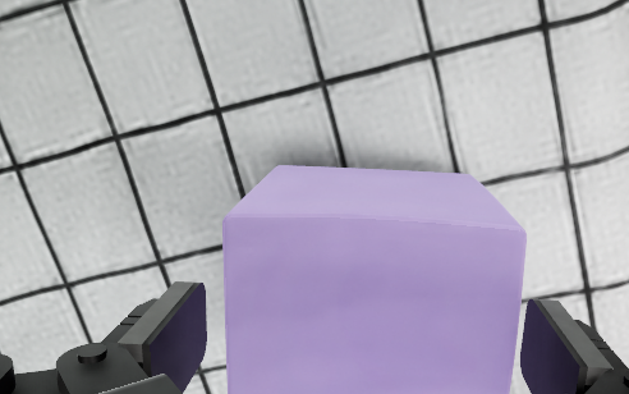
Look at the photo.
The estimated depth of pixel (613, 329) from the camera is 19 cm.
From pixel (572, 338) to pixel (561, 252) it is 8 cm.
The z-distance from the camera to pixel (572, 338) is 11 cm.
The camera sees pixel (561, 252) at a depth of 19 cm.
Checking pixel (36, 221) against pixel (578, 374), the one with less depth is pixel (578, 374).
